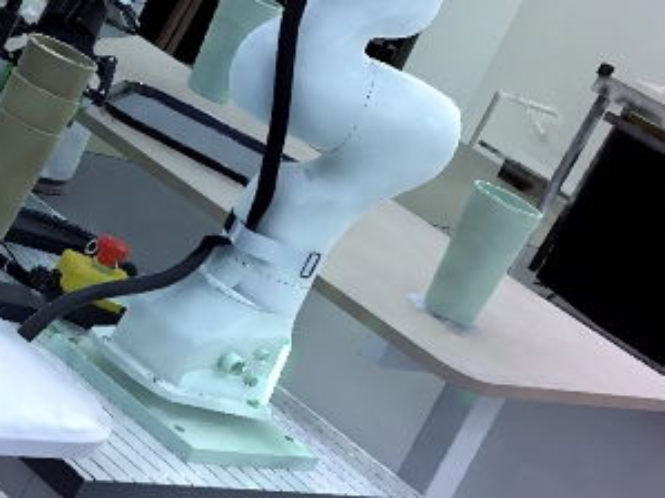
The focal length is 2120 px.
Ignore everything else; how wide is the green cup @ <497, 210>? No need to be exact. about 8 centimeters
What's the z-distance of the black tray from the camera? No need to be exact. about 292 centimeters
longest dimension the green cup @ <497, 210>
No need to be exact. about 17 centimeters
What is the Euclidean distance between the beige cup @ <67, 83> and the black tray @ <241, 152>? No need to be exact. about 54 centimeters
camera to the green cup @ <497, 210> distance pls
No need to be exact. about 249 centimeters
